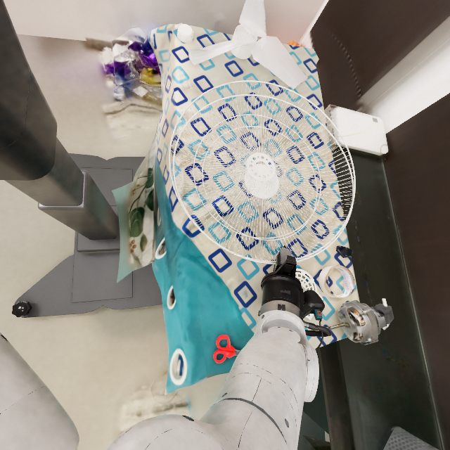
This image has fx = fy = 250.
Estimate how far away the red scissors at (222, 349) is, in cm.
51.1
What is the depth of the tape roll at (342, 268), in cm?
63.6
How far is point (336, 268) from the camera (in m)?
0.667
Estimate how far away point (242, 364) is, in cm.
26.1
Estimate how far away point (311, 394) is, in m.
0.343
